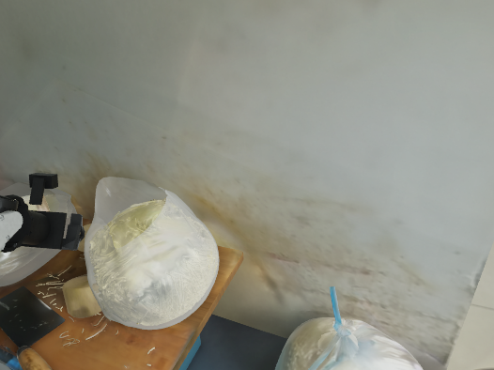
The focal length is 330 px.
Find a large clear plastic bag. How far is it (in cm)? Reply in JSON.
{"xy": [177, 287], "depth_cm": 49.7}
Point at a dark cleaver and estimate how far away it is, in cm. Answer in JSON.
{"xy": [16, 316], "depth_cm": 62.0}
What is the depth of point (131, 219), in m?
0.58
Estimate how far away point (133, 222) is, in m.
0.57
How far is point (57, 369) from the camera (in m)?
0.52
